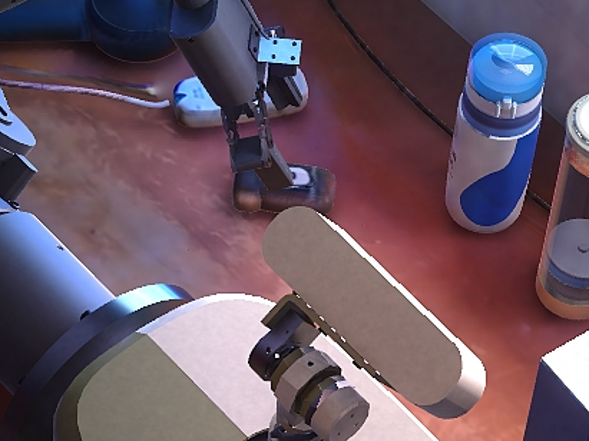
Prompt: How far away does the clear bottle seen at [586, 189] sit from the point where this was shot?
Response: Approximately 2.56 meters.

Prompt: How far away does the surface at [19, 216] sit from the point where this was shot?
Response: Approximately 2.09 meters.

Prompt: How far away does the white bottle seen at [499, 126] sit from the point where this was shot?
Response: Approximately 2.63 meters.

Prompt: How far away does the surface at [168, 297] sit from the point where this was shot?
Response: Approximately 2.02 meters.

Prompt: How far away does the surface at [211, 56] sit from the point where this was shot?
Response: Approximately 2.55 meters.

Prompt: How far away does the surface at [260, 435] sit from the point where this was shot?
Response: Approximately 1.92 meters.

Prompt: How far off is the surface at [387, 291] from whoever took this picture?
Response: Approximately 1.79 meters.

